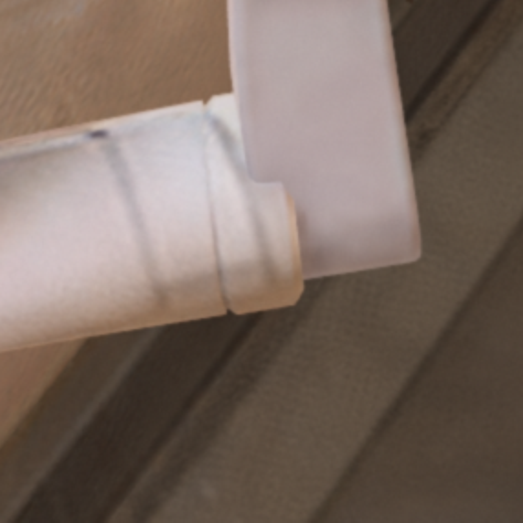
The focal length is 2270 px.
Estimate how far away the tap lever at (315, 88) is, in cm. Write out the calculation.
True span ≈ 2.0 cm
Opposite edges: (234, 100), (398, 77)
Apparent span = √((398 − 234)² + (100 − 77)²) = 166 px
Distance = focal length × true span ÷ apparent span = 2270 × 2.0 ÷ 166 = 27.3 cm
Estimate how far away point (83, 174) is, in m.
0.290
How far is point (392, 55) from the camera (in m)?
0.275
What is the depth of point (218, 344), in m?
0.500
